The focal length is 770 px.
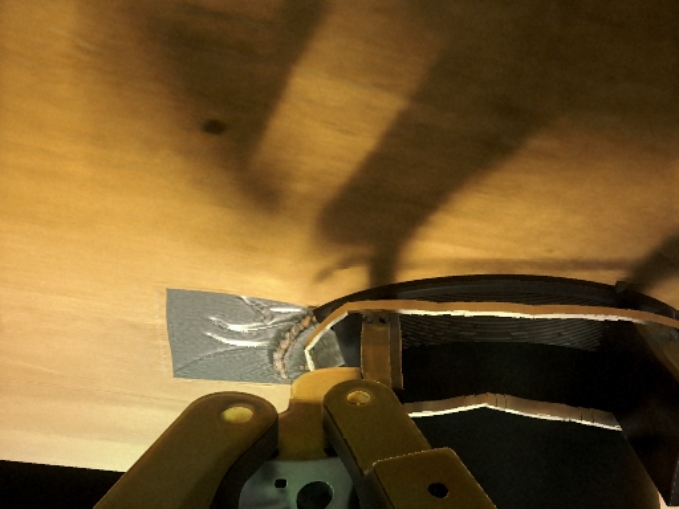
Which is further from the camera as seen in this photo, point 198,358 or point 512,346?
point 198,358

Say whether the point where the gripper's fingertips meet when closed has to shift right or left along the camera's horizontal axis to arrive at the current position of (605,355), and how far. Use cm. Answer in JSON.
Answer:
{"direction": "right", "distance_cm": 2.5}

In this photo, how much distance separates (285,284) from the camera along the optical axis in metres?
0.17

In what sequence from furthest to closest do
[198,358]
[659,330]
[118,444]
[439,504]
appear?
[118,444], [198,358], [659,330], [439,504]

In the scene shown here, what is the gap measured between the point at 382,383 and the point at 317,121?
4.5cm

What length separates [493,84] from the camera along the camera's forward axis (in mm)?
105

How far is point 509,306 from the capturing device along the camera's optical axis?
0.15m

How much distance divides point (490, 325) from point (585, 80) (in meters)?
0.07

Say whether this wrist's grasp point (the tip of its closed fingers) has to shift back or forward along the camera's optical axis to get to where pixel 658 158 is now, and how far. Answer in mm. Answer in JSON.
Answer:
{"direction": "back", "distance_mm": 48}

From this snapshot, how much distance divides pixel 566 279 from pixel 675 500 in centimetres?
4.7

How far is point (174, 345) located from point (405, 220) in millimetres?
93

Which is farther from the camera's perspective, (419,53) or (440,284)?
(440,284)

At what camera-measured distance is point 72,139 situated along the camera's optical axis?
0.12 metres

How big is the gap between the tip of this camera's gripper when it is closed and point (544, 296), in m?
0.01

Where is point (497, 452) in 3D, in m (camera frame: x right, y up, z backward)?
(0.032, -0.041, -0.158)

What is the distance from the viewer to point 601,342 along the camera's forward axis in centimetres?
17.0

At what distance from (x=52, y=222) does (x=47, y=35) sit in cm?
5.5

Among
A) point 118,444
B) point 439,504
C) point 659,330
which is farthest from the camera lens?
point 118,444

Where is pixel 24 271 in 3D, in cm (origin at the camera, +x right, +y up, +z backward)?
(-6.9, -0.4, -16.8)

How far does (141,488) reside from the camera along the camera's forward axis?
3.83 inches

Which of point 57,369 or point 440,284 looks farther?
point 57,369

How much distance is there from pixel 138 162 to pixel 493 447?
90mm

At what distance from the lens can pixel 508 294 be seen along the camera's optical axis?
162 millimetres

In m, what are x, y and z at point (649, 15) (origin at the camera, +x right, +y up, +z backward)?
(0.037, 0.029, -0.093)

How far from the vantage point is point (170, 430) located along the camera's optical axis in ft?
0.36

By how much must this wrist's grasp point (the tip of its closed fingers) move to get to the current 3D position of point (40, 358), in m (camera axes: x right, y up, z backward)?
(-0.122, -0.011, -0.057)

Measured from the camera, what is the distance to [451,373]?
16.6 cm
